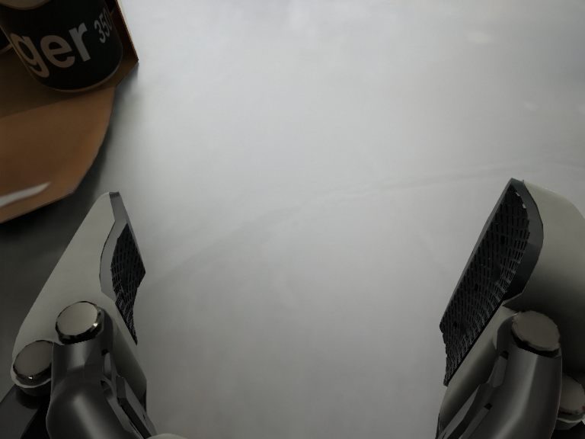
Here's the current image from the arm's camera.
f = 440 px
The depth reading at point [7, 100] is 10 inches.
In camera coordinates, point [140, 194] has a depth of 9 inches.
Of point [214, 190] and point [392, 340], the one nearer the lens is point [392, 340].
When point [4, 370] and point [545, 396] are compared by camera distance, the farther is point [4, 370].
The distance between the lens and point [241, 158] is 10 inches.
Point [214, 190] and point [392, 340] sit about 5 inches from each other.
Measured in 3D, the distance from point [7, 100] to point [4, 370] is 6 inches.
